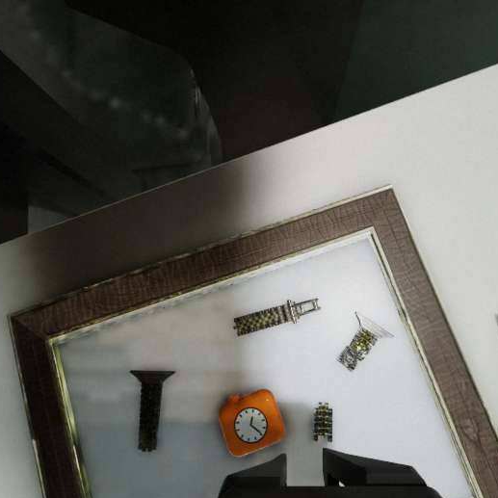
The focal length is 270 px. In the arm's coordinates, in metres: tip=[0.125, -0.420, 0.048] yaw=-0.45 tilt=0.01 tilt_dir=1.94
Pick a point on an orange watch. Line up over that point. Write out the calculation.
Orange watch: pixel (243, 416)
Going straight down, the gripper lands at: (300, 435)
Offset right in the image ≈ -0.039 m
Offset up in the image ≈ 0.017 m
Image right, in the arm's axes = (cos(yaw), sin(yaw)) = (cos(-0.45), sin(-0.45)) = (0.900, -0.435)
Image up, in the arm's axes = (-sin(yaw), cos(yaw)) = (0.435, 0.900)
Move = offset right × image right + offset up × image up = -0.039 × (0.900, -0.435) + 0.017 × (0.435, 0.900) = (-0.028, 0.032) m
New position = tip + move = (0.125, -0.420) + (-0.028, 0.032) = (0.097, -0.388) m
Distance to move = √((-0.028)² + 0.032²) = 0.043 m
Lined up already (within 0.02 m)? 0.043 ≥ 0.02, so no
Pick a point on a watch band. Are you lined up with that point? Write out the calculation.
Watch band: pixel (362, 345)
Going straight down, the gripper lands at: (300, 435)
Offset right in the image ≈ 0.045 m
Offset up in the image ≈ 0.063 m
Image right, in the arm's axes = (cos(yaw), sin(yaw)) = (cos(-0.45), sin(-0.45)) = (0.900, -0.435)
Image up, in the arm's axes = (-sin(yaw), cos(yaw)) = (0.435, 0.900)
Move = offset right × image right + offset up × image up = 0.045 × (0.900, -0.435) + 0.063 × (0.435, 0.900) = (0.068, 0.037) m
New position = tip + move = (0.125, -0.420) + (0.068, 0.037) = (0.193, -0.383) m
Distance to move = √(0.068² + 0.037²) = 0.077 m
Lined up (within 0.02 m)? 0.077 ≥ 0.02, so no
